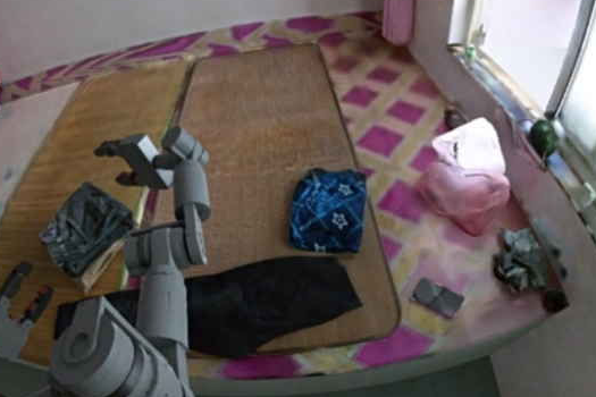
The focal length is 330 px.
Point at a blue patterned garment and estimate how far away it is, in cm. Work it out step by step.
Pixel: (325, 219)
Edge pixels: (291, 206), (364, 214)
Apparent span = √((364 − 291)² + (214 − 206)²) = 73 px
True span ≈ 23.7 cm
Distance from the camera = focal length × true span / apparent span = 330 × 23.7 / 73 = 107.1 cm
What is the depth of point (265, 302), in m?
0.876
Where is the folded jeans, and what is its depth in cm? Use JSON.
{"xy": [80, 213], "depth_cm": 104.2}
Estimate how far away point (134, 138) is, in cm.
85.5
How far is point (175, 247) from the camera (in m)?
0.538
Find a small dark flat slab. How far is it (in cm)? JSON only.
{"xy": [435, 294], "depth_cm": 82.2}
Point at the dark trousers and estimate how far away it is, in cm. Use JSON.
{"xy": [265, 293], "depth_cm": 89.9}
